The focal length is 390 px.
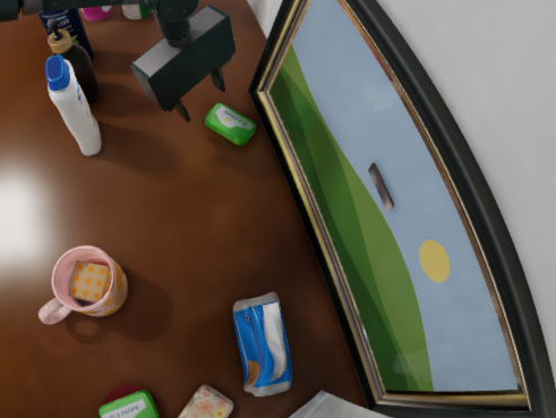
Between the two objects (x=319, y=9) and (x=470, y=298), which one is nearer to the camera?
(x=470, y=298)

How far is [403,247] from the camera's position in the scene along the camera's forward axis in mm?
470

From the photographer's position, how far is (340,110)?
1.715 feet

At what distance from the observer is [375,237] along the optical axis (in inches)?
20.42

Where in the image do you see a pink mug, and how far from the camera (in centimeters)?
(119, 286), 52.2 centimeters

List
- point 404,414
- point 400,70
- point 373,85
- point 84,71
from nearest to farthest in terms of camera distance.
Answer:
point 400,70
point 373,85
point 404,414
point 84,71

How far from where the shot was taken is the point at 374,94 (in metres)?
0.45

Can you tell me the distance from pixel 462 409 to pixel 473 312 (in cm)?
12.6

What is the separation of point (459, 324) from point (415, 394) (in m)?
0.16

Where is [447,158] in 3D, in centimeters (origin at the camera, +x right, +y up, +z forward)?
(16.5, 4.9, 35.6)

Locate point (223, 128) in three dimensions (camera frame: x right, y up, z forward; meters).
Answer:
(-0.095, 0.143, 0.686)

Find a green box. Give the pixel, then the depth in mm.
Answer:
[224,124], 690 mm

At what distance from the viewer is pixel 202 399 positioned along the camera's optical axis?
20.99 inches

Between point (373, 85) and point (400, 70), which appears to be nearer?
point (400, 70)

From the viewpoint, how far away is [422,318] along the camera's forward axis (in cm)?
45.8

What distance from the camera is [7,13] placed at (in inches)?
10.29

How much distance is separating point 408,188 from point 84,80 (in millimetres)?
558

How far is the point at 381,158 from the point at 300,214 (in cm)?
22.3

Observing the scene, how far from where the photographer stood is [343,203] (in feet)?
1.87
